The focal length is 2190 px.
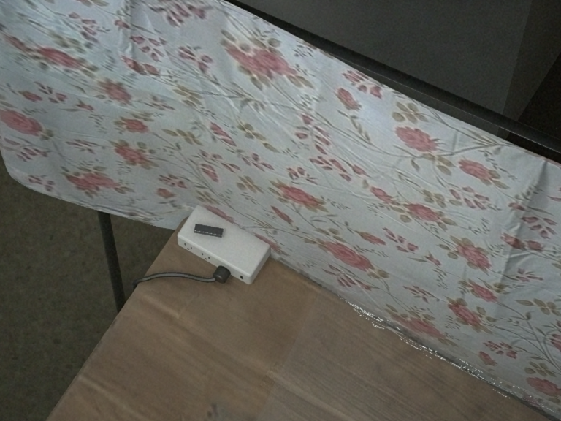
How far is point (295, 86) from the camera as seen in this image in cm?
287.7

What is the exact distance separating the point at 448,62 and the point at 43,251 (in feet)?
2.994

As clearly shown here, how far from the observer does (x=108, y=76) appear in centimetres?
311.6

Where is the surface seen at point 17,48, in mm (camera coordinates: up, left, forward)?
(232, 376, 3133)

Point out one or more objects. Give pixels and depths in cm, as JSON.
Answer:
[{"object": "white power strip", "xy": [223, 250], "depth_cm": 350.0}]

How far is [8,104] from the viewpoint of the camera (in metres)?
3.349

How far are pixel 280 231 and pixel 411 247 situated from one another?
300 millimetres

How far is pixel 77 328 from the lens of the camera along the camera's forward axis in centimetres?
439.5

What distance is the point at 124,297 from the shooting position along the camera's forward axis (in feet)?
14.158

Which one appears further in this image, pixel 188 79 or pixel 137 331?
pixel 137 331

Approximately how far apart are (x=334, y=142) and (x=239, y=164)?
0.288m

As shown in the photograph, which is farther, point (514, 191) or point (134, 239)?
point (134, 239)

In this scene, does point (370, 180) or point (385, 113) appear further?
point (370, 180)

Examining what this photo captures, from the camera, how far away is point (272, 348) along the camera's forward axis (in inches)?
137.19

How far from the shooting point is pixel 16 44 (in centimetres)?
312.3

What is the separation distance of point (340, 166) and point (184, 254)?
23.04 inches

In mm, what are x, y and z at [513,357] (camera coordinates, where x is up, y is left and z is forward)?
(-225, -356, 3351)

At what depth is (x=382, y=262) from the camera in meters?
3.271
